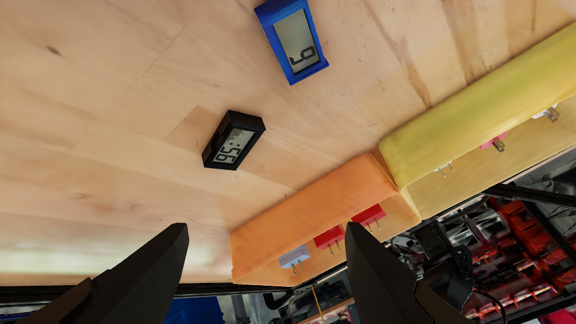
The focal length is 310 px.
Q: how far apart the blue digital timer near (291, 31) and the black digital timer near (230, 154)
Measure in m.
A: About 0.127 m.
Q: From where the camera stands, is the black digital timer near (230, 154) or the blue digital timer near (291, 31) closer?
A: The nearer one is the blue digital timer.
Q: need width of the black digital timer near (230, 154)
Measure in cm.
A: Somewhere near 3.6 cm.
